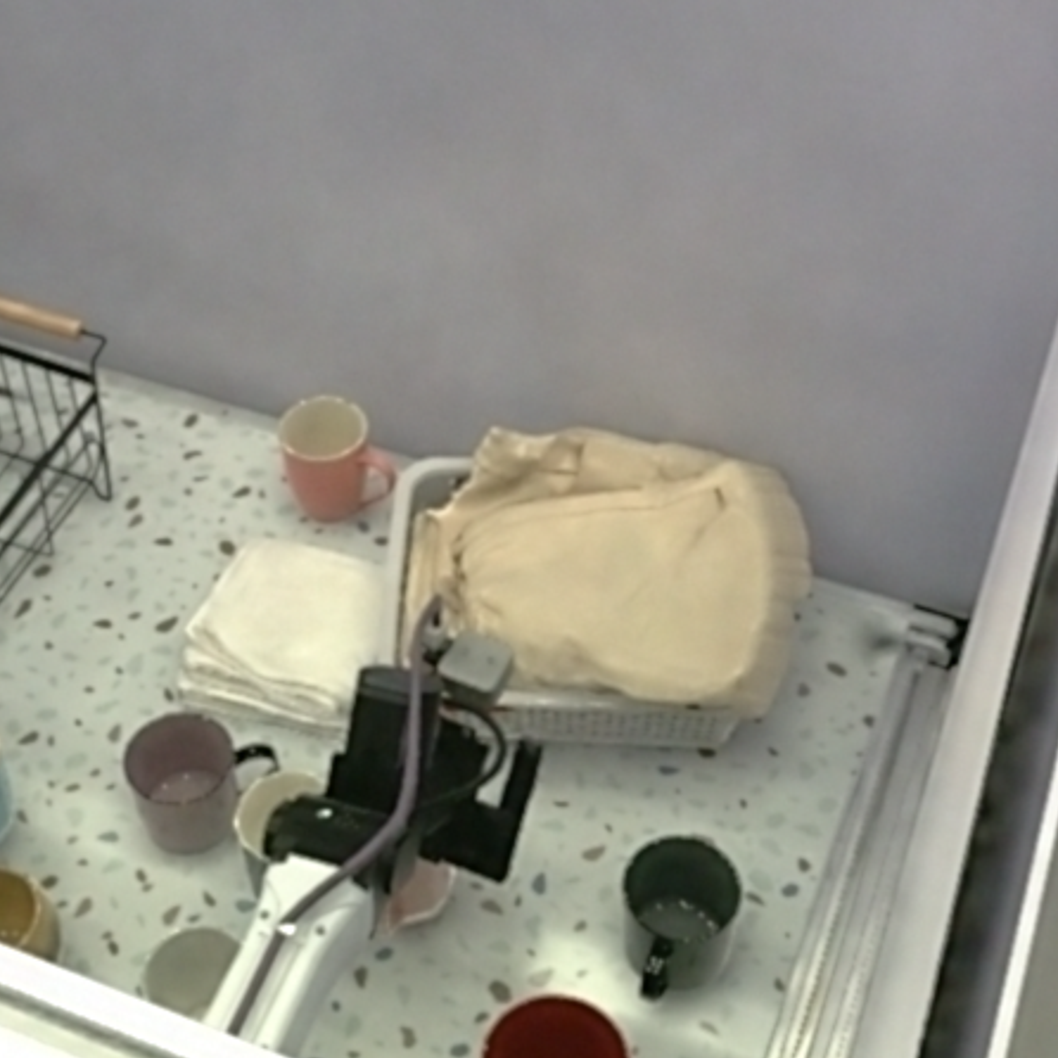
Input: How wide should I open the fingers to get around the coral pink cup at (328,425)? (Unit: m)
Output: 0.09 m
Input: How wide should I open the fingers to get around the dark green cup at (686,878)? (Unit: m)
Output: 0.09 m
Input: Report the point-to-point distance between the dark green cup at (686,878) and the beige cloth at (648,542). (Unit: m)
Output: 0.28 m
